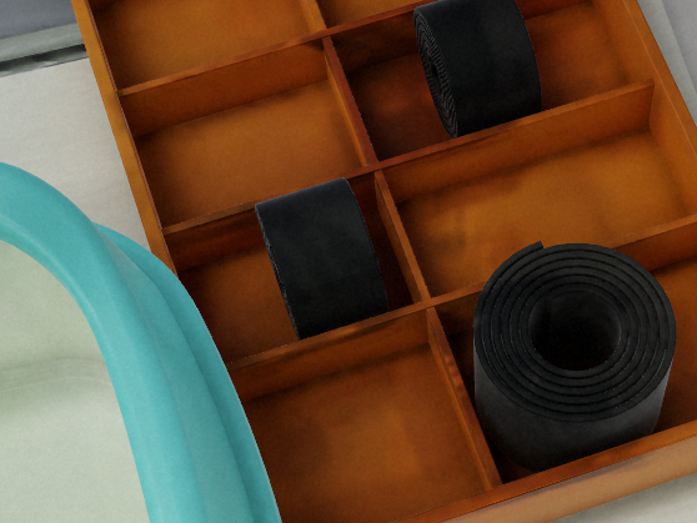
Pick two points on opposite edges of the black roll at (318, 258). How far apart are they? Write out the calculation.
Physical span ≈ 4.7 cm
Endpoints: (274, 273), (372, 242)
Span in the image = √((372 - 274)² + (273 - 242)²) = 103 px
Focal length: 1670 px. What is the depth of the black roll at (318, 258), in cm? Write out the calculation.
Distance from the camera = focal length · physical span / span in the image = 1670 · 4.7 / 103 = 76.2 cm
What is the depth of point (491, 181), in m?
0.80
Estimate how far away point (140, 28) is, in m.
0.84
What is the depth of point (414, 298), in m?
0.77
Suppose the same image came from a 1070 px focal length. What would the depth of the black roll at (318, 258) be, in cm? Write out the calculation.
Distance from the camera = focal length · physical span / span in the image = 1070 · 4.7 / 103 = 48.8 cm
